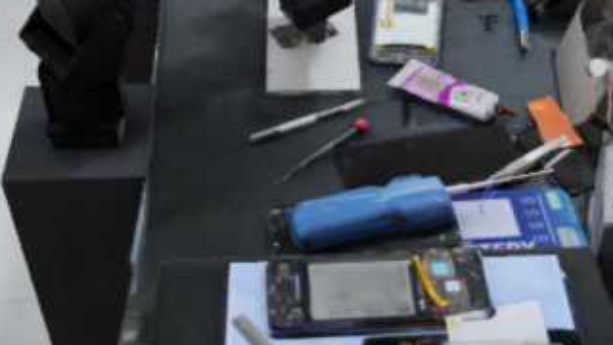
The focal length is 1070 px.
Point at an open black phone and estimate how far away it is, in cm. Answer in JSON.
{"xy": [456, 288], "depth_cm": 81.2}
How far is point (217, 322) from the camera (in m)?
0.798
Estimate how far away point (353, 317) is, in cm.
78.6
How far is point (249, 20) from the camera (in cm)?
116.2
